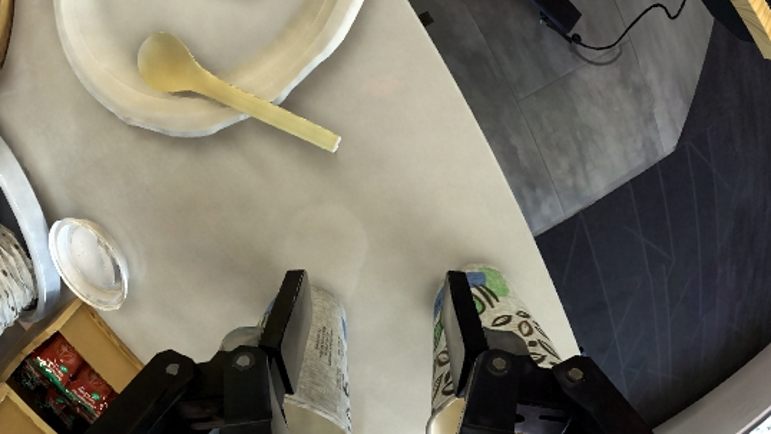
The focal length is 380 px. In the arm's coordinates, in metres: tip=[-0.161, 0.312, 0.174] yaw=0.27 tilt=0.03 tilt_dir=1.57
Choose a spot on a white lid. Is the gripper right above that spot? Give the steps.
White lid: at (89, 272)
Where the gripper would land: (380, 175)
Gap right in the picture ≈ -0.273 m
Gap up in the picture ≈ -0.094 m
Picture right, in the arm's axes = (cos(yaw), sin(yaw)) = (cos(0.27), sin(0.27)) = (0.964, 0.267)
Picture up, in the arm's axes = (-sin(yaw), cos(yaw)) = (-0.267, 0.964)
Move = gap right × picture right + gap up × picture up = -0.273 × (0.964, 0.267) + (-0.094) × (-0.267, 0.964) = (-0.238, -0.164) m
New position = tip + move = (-0.161, 0.312) + (-0.238, -0.164) = (-0.399, 0.148) m
Length of the move = √((-0.238)² + (-0.164)²) = 0.289 m
Lined up (within 0.02 m)? 0.289 ≥ 0.02, so no
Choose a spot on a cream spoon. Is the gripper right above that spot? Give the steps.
Cream spoon: at (168, 60)
Where the gripper would land: (380, 175)
Gap right in the picture ≈ -0.134 m
Gap up in the picture ≈ 0.080 m
Picture right, in the arm's axes = (cos(yaw), sin(yaw)) = (cos(0.27), sin(0.27)) = (0.964, 0.267)
Picture up, in the arm's axes = (-sin(yaw), cos(yaw)) = (-0.267, 0.964)
Move = gap right × picture right + gap up × picture up = -0.134 × (0.964, 0.267) + 0.080 × (-0.267, 0.964) = (-0.151, 0.041) m
New position = tip + move = (-0.161, 0.312) + (-0.151, 0.041) = (-0.312, 0.353) m
Length of the move = √((-0.151)² + 0.041²) = 0.156 m
Lined up (within 0.02 m)? 0.156 ≥ 0.02, so no
